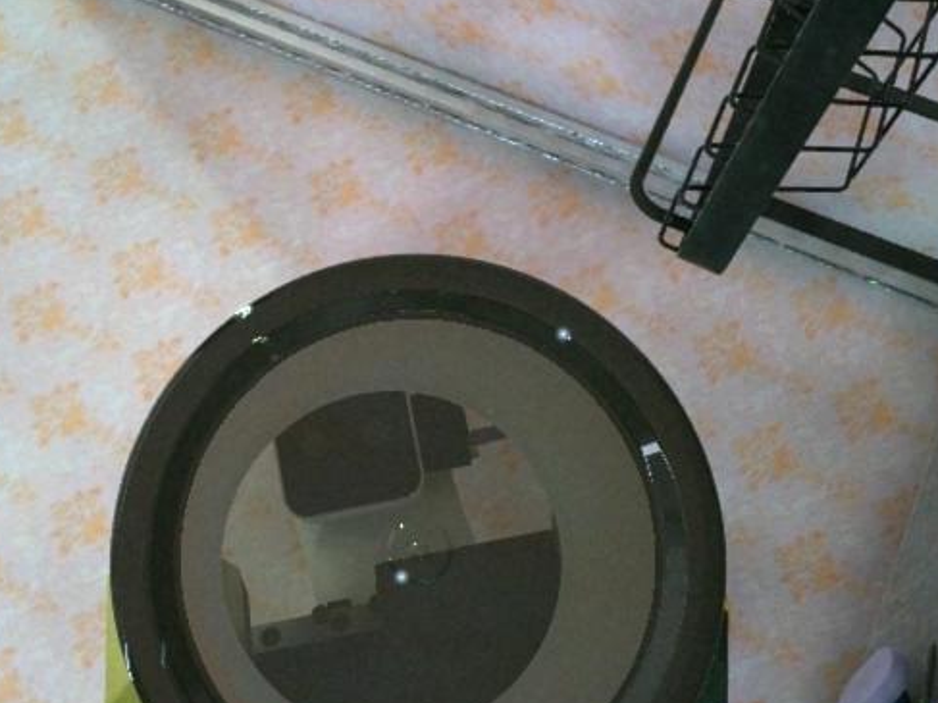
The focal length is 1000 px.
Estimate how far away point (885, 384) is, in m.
0.84
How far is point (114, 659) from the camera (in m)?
0.21
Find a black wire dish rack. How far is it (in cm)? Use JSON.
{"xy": [842, 4], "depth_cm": 27.4}
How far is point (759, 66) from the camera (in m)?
0.44
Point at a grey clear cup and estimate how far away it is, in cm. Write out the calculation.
Position in the image: (403, 522)
Edges: (110, 552), (726, 552)
Apparent span = 726 - 110 = 616 px
True span: about 5.9 cm
Distance from the camera = focal length * true span / apparent span = 1000 * 5.9 / 616 = 9.6 cm
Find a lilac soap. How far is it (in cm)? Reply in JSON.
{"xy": [877, 676], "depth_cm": 61.0}
